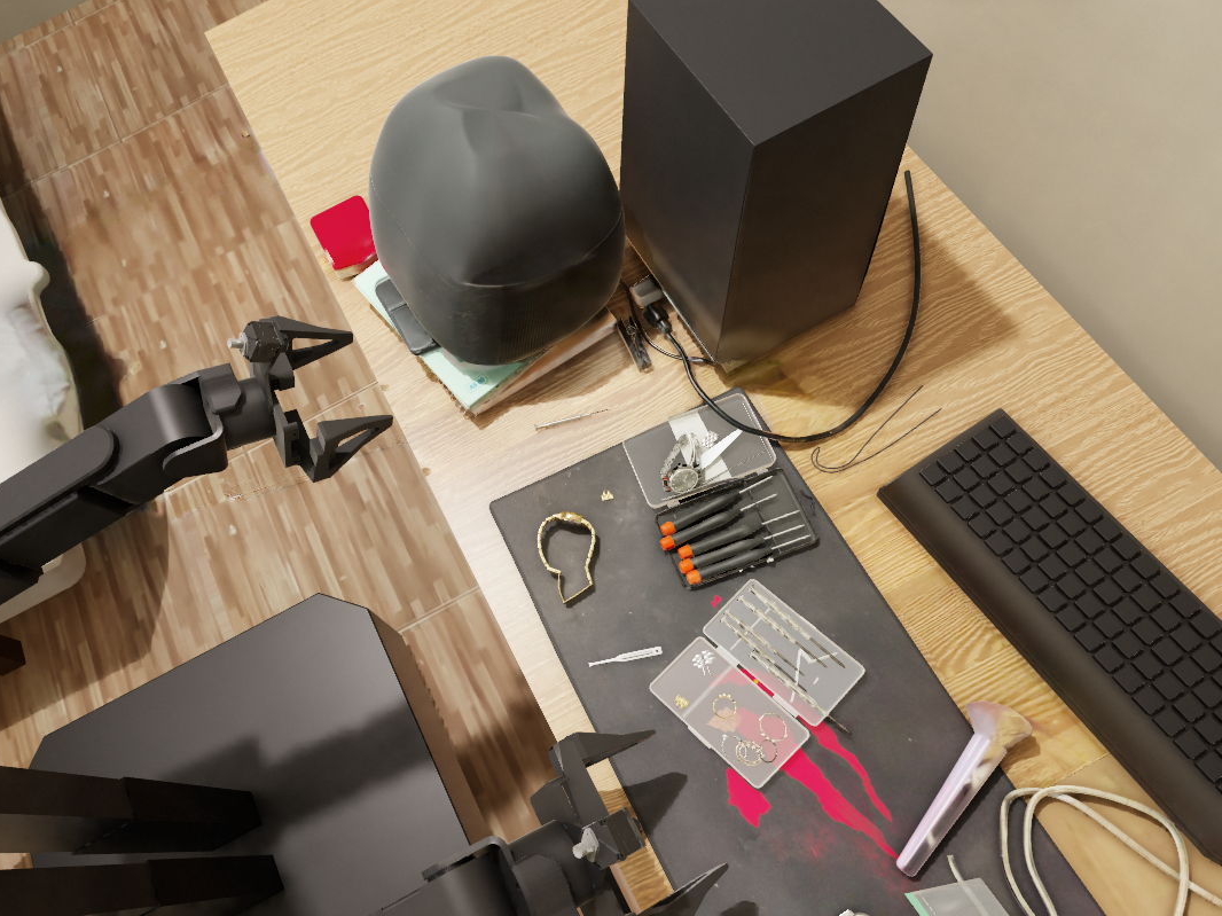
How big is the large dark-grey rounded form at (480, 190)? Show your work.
Real size ≈ 25.4 cm
Endpoints: (413, 88), (573, 333)
Size in pixels = √((573 − 413)² + (333 − 88)²) = 293 px
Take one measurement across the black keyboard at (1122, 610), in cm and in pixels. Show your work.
Real size ≈ 13.6 cm
Endpoints: (1045, 682), (1168, 569)
Size in pixels = √((1168 − 1045)² + (682 − 569)²) = 167 px
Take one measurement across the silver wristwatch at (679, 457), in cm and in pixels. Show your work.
Real size ≈ 5.2 cm
Endpoints: (678, 437), (681, 492)
Size in pixels = √((681 − 678)² + (492 − 437)²) = 55 px
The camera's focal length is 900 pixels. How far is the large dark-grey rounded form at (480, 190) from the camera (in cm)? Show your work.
Distance from the camera = focal length × real size / size in pixels = 900 × 25.4 / 293 = 78.0 cm
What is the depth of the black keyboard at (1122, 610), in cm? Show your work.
Distance from the camera = focal length × real size / size in pixels = 900 × 13.6 / 167 = 73.3 cm
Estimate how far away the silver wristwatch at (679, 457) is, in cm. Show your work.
Distance from the camera = focal length × real size / size in pixels = 900 × 5.2 / 55 = 85.1 cm
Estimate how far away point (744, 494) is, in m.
0.82
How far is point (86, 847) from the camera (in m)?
0.98
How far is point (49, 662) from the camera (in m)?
1.73
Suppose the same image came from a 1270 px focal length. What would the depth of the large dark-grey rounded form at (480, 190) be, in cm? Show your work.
Distance from the camera = focal length × real size / size in pixels = 1270 × 25.4 / 293 = 110.1 cm
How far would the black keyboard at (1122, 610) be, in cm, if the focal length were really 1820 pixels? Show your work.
Distance from the camera = focal length × real size / size in pixels = 1820 × 13.6 / 167 = 148.2 cm
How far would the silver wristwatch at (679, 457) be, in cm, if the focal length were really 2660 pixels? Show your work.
Distance from the camera = focal length × real size / size in pixels = 2660 × 5.2 / 55 = 251.5 cm
